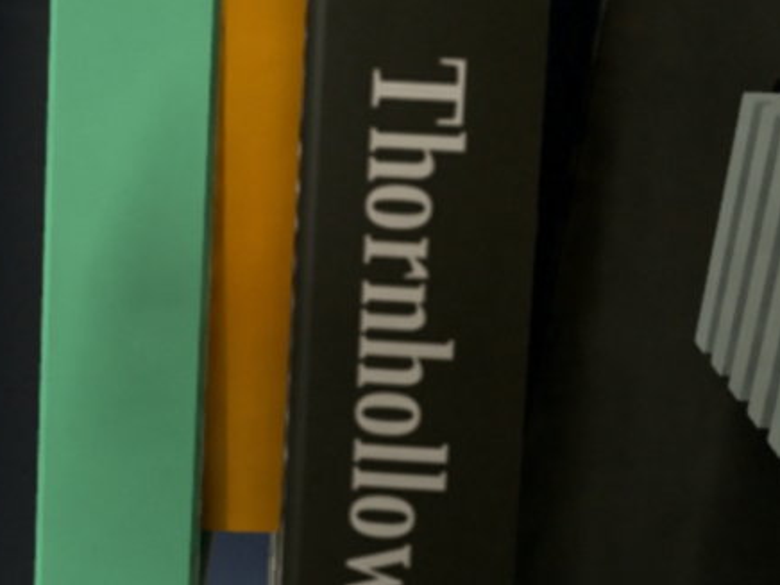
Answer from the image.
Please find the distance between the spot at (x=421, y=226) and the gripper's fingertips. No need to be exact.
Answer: 2 cm
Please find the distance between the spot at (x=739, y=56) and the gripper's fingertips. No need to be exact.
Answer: 8 cm
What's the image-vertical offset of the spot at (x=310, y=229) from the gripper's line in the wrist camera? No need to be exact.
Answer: 1 cm down
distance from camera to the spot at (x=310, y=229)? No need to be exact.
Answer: 12 cm
